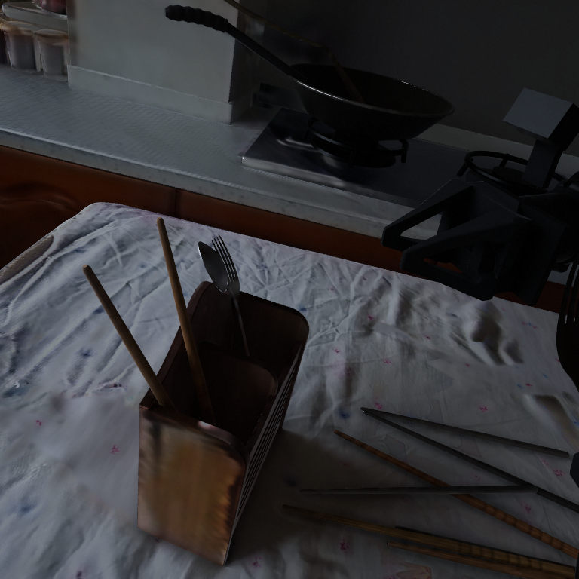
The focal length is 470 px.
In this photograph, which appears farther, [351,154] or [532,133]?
[351,154]

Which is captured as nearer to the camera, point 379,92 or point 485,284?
point 485,284

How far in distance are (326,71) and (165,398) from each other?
0.954 m

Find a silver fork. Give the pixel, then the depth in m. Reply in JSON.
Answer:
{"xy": [237, 284], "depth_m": 0.382}

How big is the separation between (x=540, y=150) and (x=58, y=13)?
1.122 m

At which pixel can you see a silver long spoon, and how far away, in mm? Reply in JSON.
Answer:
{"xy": [219, 277], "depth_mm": 337}

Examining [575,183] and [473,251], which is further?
[575,183]

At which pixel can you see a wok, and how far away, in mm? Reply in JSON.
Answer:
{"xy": [382, 117], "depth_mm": 823}

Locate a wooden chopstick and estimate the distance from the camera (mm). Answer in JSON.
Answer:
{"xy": [137, 351], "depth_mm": 259}

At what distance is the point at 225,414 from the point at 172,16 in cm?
70.6

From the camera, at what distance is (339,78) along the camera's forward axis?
3.489 feet

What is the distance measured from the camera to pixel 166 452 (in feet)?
0.978

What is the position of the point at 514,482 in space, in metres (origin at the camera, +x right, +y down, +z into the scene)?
(0.218, 0.188, 0.459)

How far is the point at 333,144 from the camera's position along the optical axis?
912 millimetres

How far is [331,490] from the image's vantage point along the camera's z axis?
0.412 metres

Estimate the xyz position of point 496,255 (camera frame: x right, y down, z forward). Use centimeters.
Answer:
(14.8, -2.4, 33.9)

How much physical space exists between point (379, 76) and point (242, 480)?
40.03 inches

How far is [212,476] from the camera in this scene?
11.62 inches

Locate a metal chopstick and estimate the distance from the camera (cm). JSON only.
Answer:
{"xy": [432, 442], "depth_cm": 47.8}

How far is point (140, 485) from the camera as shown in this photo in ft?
1.074

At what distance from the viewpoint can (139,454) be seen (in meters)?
0.309

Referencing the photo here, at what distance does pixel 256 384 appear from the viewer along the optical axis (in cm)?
34.1
